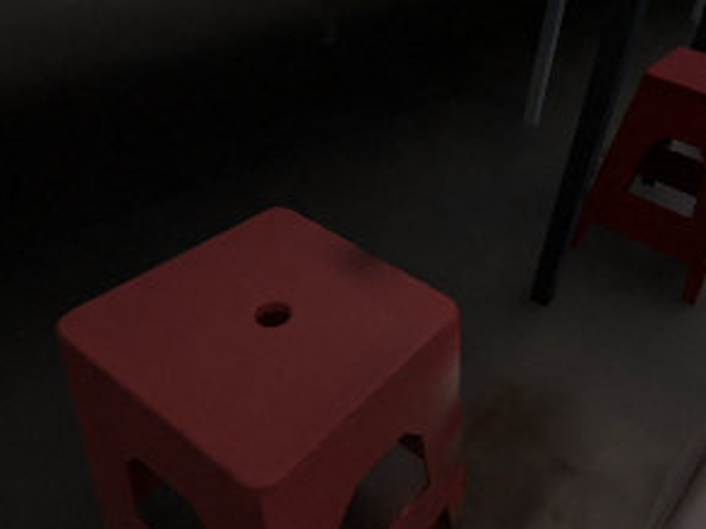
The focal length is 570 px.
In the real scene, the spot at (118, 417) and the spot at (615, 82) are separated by 32.4 inches, point to point.
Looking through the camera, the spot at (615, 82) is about 34.3 inches away.
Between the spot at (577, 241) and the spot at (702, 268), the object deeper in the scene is the spot at (577, 241).
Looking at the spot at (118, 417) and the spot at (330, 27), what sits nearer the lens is the spot at (118, 417).
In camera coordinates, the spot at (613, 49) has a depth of 33.4 inches.
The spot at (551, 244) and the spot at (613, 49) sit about 15.3 inches from each other.
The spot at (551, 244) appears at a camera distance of 43.2 inches.
